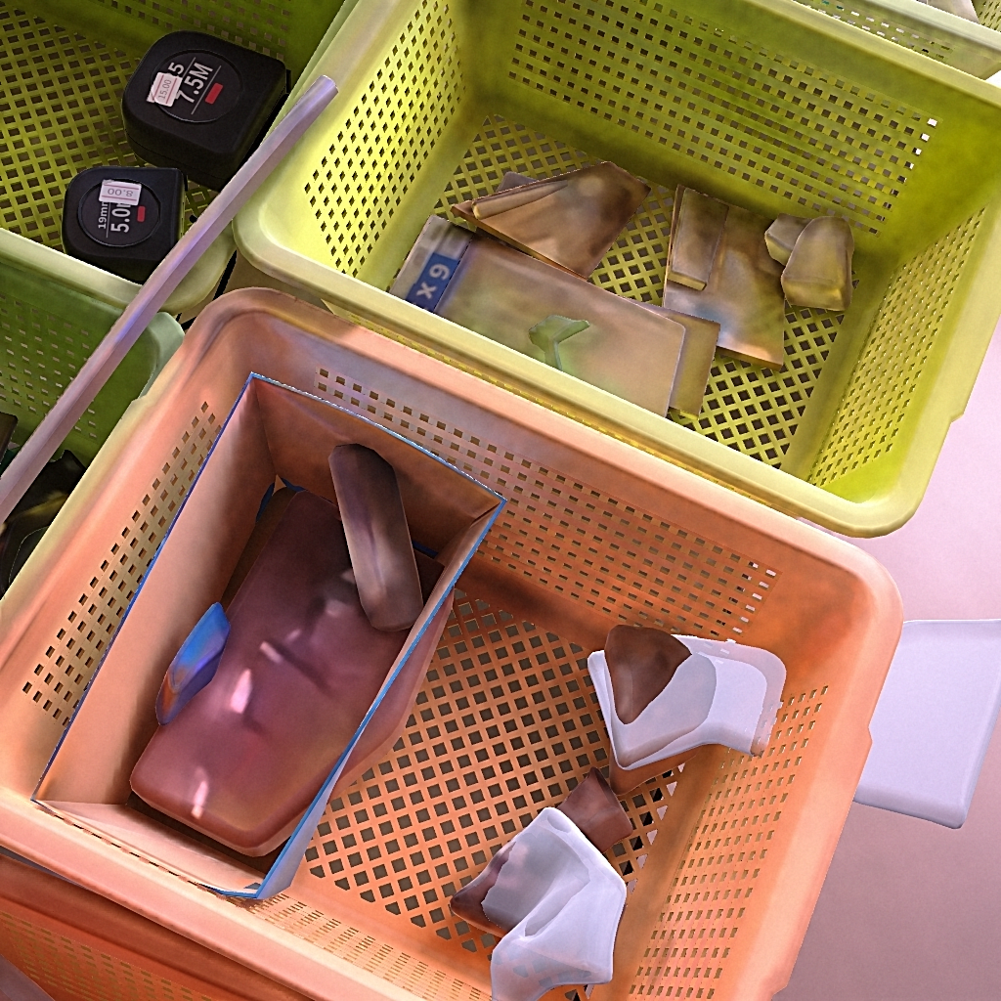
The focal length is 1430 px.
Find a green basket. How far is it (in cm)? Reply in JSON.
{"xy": [276, 224], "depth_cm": 73.5}
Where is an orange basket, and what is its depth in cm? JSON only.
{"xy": [311, 943], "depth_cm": 60.0}
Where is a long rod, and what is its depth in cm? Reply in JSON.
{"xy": [22, 460], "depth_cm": 64.6}
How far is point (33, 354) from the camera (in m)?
0.748
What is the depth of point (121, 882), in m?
0.589
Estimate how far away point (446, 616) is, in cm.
74.6
